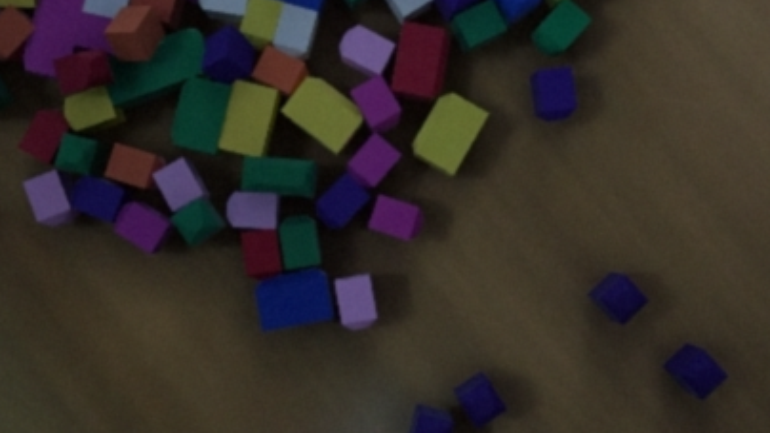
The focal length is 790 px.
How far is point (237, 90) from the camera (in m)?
0.181
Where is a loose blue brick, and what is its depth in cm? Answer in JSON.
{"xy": [311, 304], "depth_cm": 17.9}
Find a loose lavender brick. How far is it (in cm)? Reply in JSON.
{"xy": [48, 205], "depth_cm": 18.0}
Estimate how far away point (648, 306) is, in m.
0.188
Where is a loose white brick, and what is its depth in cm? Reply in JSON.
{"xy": [296, 21], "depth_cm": 18.2}
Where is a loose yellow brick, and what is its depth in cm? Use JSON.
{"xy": [84, 105], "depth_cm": 18.1}
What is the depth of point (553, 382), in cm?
18.7
